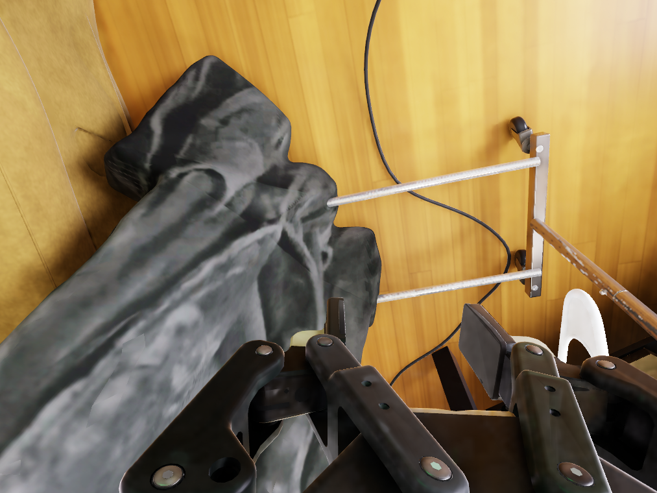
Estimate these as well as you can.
larger camera distance the white coat hanger at 586,327 or the spot at 42,79 = spot at 42,79
depth at the spot at 350,181 (cm) = 91.5
the spot at 565,189 z-depth (cm) = 91.3
camera-to-metal clothes rack at 539,145 distance (cm) = 77.0
true distance the white coat hanger at 586,327 to the spot at 655,173 (cm) = 84.7
farther item, the spot at 655,173 vs the spot at 331,490 = spot at 655,173
